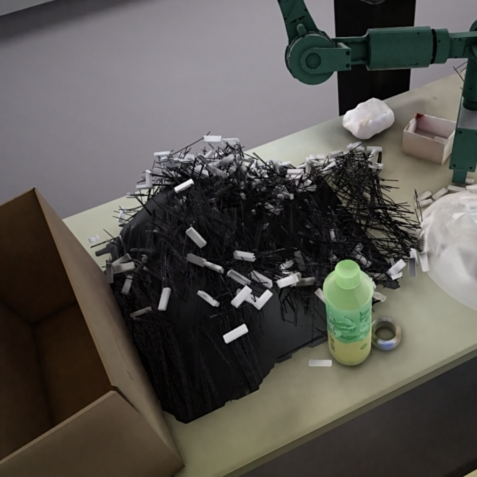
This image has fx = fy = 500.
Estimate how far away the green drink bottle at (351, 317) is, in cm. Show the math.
Physical size ≈ 5.9 cm
Edge pixels: (326, 317), (371, 317)
Apparent size = 371 − 326 = 45 px
Depth = focal length × physical size / apparent size = 500 × 5.9 / 45 = 65.6 cm
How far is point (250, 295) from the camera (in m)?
0.684
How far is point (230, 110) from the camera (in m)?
2.532
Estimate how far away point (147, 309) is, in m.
0.723
